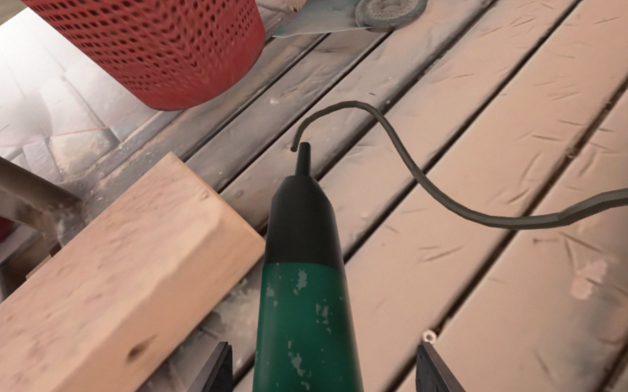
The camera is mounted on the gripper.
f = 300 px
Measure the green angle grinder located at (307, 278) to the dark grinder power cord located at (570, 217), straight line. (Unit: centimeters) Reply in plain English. The distance separating the green angle grinder located at (307, 278) and the dark grinder power cord located at (570, 217) is roughly 12.7 centimeters.
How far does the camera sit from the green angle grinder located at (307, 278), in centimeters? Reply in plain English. The z-distance from the camera to the green angle grinder located at (307, 278) is 17.0 centimeters.
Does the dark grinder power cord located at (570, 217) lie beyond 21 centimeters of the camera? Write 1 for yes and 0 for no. 0
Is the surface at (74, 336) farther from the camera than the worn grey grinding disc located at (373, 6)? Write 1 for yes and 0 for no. 0
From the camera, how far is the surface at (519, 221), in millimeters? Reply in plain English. The surface at (519, 221) sits 147 millimeters from the camera.
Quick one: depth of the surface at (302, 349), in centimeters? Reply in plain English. From the lens, the surface at (302, 349) is about 14.7 centimeters away.
